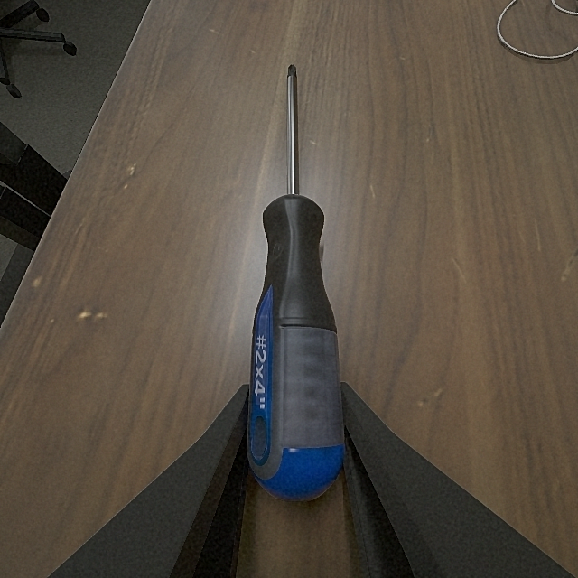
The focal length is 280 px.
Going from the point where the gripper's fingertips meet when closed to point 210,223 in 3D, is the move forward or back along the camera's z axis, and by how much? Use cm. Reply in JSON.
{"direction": "forward", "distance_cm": 4.2}

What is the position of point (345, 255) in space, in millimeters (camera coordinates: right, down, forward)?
(28, -17, 142)

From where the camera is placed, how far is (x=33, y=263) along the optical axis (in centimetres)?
14.4

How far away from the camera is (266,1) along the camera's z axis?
210 mm

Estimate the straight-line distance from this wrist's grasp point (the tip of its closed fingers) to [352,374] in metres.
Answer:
0.031

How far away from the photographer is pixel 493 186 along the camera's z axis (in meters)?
0.154

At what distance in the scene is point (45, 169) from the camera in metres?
0.554

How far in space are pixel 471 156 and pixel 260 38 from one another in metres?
0.163

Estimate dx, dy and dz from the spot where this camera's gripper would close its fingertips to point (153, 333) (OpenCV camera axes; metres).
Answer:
(-0.065, -0.020, 0.024)

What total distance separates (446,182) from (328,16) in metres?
0.157

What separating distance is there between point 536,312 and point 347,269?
89 mm

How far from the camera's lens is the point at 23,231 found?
53.4 centimetres

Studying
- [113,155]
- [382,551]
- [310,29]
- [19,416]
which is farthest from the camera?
[310,29]

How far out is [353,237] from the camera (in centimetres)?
14.5

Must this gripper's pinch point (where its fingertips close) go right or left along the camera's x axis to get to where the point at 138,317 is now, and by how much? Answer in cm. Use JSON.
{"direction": "left", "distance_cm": 7.3}

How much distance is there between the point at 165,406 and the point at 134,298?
0.053 m

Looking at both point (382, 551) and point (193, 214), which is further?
point (193, 214)

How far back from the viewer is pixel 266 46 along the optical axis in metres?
0.194

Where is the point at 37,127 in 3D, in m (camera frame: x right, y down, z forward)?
(-1.193, -0.764, 1.340)

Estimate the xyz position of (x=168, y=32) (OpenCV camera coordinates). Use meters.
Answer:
(-0.085, -0.181, 0.200)

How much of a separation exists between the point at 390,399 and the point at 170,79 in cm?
22.9

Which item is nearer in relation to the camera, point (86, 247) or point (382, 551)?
point (382, 551)

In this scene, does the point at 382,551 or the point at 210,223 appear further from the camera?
the point at 210,223

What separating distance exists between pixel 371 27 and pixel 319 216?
0.176 m

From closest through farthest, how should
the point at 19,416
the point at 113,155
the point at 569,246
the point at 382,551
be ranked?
the point at 382,551, the point at 19,416, the point at 569,246, the point at 113,155

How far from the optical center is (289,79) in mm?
162

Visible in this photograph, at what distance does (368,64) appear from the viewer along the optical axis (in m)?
0.186
